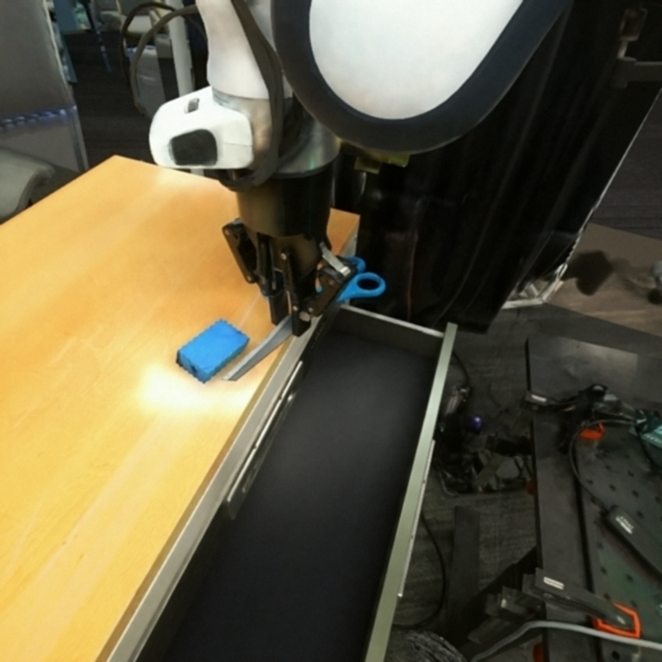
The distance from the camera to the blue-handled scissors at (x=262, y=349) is 42.7 centimeters.
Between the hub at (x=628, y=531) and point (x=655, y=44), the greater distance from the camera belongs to point (x=655, y=44).
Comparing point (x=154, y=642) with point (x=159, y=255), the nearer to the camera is point (x=154, y=642).
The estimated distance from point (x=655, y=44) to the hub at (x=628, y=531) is 137.4 centimeters.
